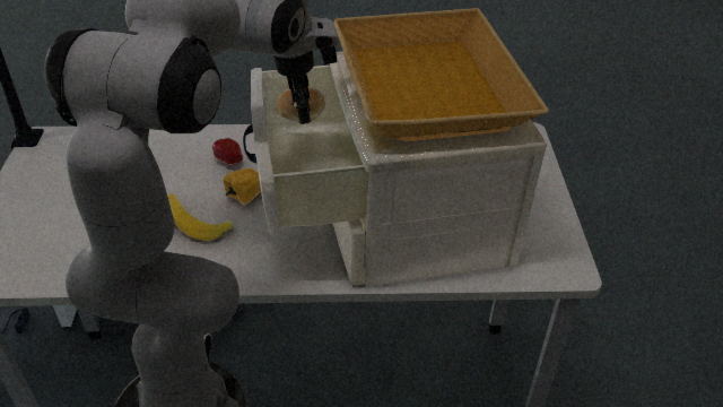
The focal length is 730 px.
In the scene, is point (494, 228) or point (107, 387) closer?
point (494, 228)

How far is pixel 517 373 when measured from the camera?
225.9 centimetres

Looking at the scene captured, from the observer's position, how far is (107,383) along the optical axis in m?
2.212

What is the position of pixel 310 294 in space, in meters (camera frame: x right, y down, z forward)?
(-0.107, 0.189, 1.506)

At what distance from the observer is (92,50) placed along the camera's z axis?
855 mm

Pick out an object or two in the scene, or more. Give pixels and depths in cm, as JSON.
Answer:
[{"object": "orange-yellow rectangular container", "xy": [467, 93], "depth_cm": 145.4}, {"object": "yellow banana", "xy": [208, 232], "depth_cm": 159.9}, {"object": "red bell pepper", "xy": [234, 154], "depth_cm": 177.5}, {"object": "orange yellow bell pepper", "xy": [237, 182], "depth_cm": 167.1}]

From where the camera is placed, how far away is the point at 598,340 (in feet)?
7.735

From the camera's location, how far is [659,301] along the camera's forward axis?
8.159ft

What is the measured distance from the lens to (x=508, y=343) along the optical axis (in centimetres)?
234.6

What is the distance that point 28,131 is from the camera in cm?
186.9

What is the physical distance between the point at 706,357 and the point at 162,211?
1.997m

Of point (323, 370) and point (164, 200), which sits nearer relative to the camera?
point (164, 200)

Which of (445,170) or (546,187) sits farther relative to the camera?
(546,187)

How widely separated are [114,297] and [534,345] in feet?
5.377

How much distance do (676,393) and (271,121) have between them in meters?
1.502

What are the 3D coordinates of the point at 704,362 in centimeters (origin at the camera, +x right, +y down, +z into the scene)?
(108.7, 50.3, 230.0)

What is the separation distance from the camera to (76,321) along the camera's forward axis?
238.9 cm

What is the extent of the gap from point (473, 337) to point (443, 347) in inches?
4.37
